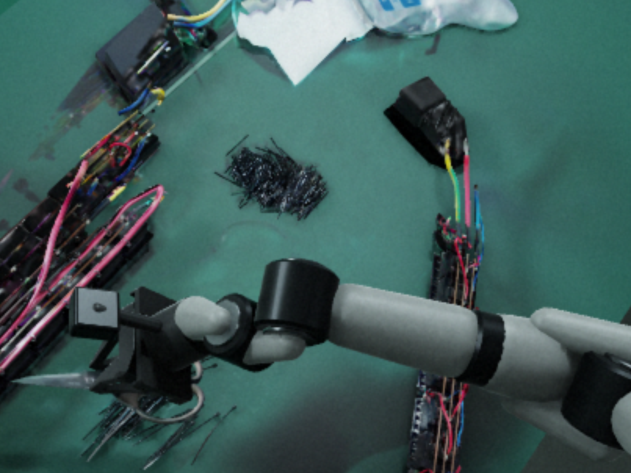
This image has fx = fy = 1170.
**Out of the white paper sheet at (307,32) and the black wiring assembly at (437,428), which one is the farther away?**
The white paper sheet is more distant.

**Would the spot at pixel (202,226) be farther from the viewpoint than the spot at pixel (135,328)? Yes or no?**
yes

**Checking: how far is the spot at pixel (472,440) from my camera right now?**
It's roughly 1.28 m from the lens.

